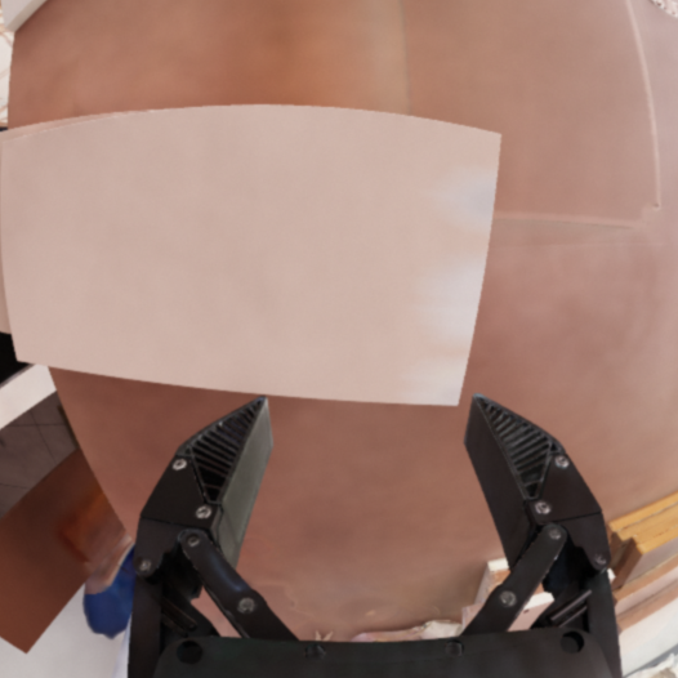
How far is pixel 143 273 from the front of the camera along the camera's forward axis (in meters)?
0.175

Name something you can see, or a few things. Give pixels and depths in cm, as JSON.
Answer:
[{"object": "small panel", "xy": [232, 258], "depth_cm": 17.3}]

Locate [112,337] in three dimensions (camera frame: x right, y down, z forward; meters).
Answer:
(-0.131, -0.001, 0.187)

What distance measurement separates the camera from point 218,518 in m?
0.095

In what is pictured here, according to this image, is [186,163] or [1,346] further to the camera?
[1,346]

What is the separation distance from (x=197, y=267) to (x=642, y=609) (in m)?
0.630

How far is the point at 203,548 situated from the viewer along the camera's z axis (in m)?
0.083

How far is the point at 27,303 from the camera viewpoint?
18.0 centimetres

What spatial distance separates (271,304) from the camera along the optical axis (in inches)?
7.12

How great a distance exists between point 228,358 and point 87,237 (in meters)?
0.107

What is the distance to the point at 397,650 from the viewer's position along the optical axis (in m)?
0.047

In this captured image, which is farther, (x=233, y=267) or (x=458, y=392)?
(x=458, y=392)

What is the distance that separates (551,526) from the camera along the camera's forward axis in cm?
8.2

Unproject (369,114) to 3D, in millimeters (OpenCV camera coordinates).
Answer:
(13, -104, 149)

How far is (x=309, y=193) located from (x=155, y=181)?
0.080 metres

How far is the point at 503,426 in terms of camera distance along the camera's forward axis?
13.1 cm

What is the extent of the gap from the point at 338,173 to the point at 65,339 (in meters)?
0.189

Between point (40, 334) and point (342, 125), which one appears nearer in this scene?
point (342, 125)
